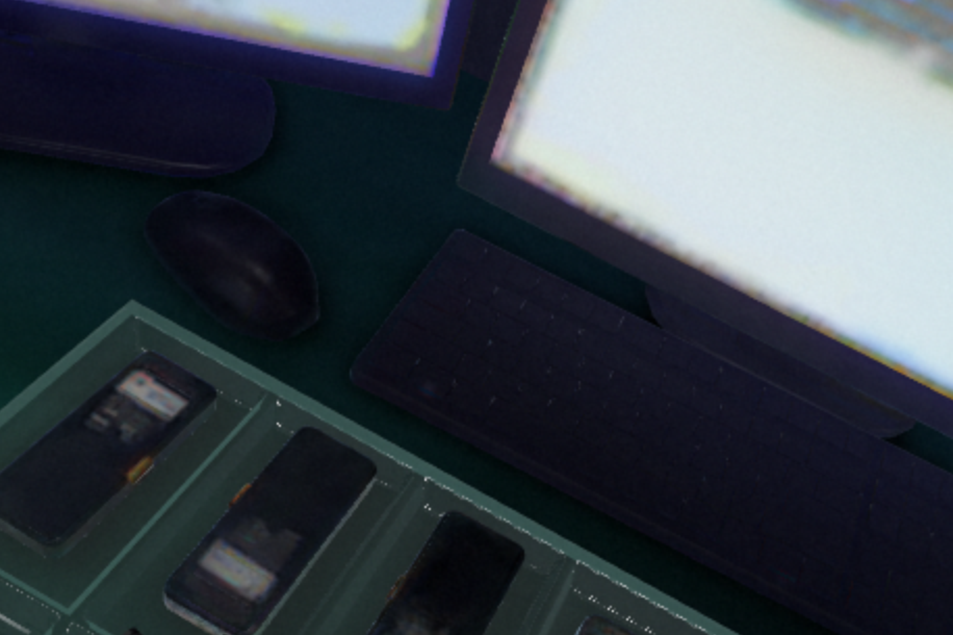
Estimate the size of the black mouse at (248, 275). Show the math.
True size ≈ 11.1 cm
Opposite edges: (170, 197), (304, 330)
Size in pixels = sqrt((304 - 170)^2 + (330 - 197)^2) = 189 px
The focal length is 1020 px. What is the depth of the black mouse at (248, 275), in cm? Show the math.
Depth = focal length * true size / size in pixels = 1020 * 11.1 / 189 = 59.9 cm
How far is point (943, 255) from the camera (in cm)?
50.7
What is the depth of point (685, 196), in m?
0.54
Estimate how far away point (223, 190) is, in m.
0.63
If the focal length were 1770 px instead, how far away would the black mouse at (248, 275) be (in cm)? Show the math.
Depth = focal length * true size / size in pixels = 1770 * 11.1 / 189 = 104.0 cm
